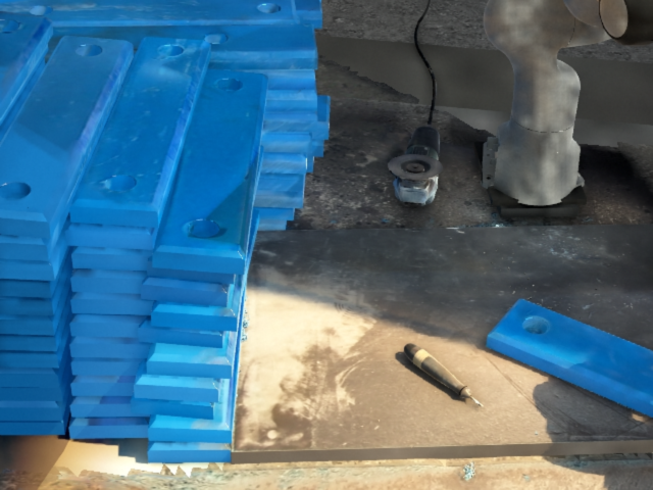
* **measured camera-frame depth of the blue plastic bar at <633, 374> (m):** 1.7
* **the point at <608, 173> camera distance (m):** 2.2
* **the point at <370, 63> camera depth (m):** 2.5
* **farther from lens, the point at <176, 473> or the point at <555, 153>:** point at <555, 153>
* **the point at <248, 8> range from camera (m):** 2.0
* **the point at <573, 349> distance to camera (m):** 1.7
